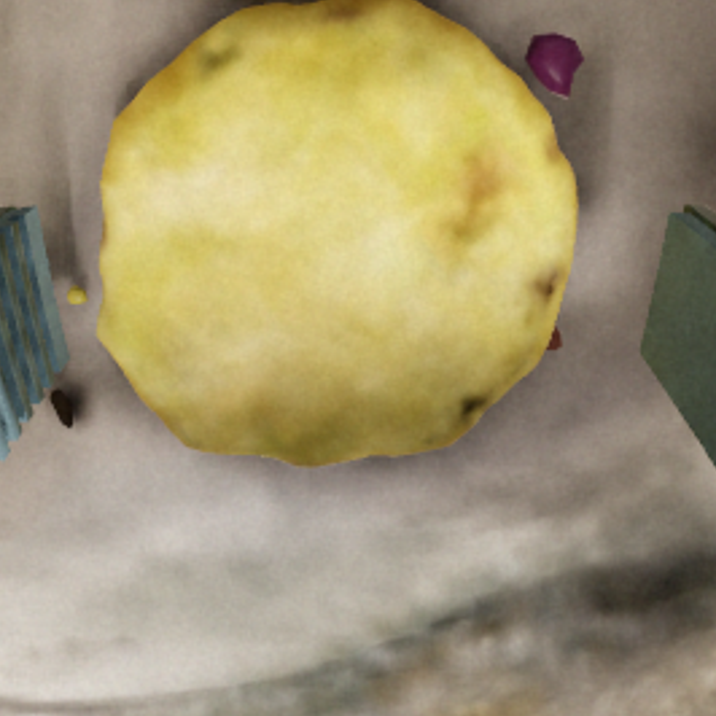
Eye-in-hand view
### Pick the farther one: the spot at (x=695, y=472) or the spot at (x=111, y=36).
the spot at (x=695, y=472)

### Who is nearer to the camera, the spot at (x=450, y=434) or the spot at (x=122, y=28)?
the spot at (x=122, y=28)

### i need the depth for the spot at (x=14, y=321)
2.9 in

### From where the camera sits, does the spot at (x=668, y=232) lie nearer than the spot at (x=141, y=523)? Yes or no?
yes

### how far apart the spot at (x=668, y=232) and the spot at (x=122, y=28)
3.4 in

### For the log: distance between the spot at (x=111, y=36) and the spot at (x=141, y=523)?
3.6 in

